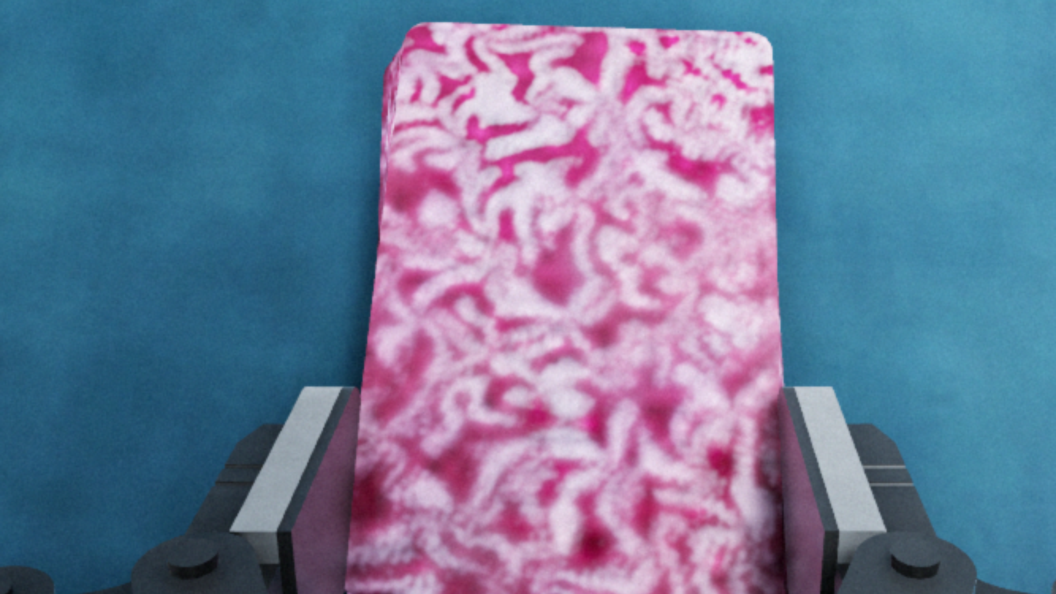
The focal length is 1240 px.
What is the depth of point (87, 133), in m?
0.224
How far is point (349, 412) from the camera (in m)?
0.160
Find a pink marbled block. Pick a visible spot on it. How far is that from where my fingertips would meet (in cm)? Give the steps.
Where the fingertips would meet: pixel (568, 458), depth ~ 16.8 cm
Pink marbled block: pixel (559, 475), depth ~ 16.4 cm
Forward = object depth - fingertip depth = 16.4 - 16.8 = -0.4 cm
Right of the fingertips ~ -0.1 cm
Down from the fingertips ~ 0.2 cm
Distance = sqrt(forward**2 + right**2 + down**2) = sqrt((-0.4)**2 + (-0.1)**2 + 0.2**2) = 0.5 cm
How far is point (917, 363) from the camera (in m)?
0.206
